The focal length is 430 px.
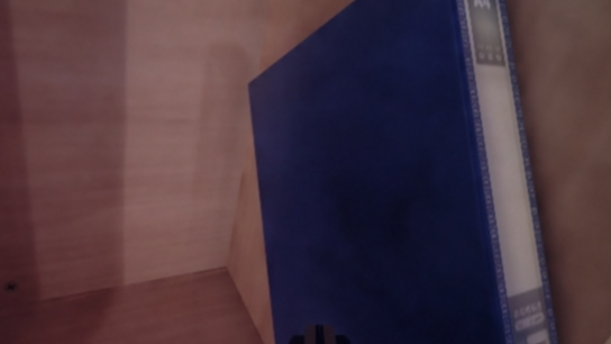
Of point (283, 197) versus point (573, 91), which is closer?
point (573, 91)

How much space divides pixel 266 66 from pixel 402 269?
286 millimetres

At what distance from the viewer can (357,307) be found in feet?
0.872

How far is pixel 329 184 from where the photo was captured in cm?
28.5

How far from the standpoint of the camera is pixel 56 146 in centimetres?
40.7

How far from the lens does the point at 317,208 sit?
30.0 centimetres

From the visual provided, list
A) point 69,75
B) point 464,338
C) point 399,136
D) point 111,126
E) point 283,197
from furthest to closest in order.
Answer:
point 111,126 → point 69,75 → point 283,197 → point 399,136 → point 464,338

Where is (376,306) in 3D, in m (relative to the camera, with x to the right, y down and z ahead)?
(0.042, 0.078, 0.249)

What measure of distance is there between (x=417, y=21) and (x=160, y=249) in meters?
0.429

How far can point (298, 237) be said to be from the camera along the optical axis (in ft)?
1.073

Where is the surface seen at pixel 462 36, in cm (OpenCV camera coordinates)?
(7.0, -6.0, 18.9)

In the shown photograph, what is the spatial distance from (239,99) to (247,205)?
0.127m

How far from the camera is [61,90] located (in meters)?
0.383

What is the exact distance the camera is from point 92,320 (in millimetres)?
477

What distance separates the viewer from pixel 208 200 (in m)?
0.523

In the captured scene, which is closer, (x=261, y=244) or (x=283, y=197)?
(x=283, y=197)

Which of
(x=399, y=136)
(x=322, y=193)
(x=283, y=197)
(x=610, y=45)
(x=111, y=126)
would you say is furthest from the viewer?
(x=111, y=126)

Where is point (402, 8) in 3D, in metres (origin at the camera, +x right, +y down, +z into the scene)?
(0.049, -0.083, 0.216)

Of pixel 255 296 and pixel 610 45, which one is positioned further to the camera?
pixel 255 296

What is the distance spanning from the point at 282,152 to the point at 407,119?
14.2cm

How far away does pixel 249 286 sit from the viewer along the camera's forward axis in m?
0.522

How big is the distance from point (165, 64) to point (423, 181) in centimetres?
30.1
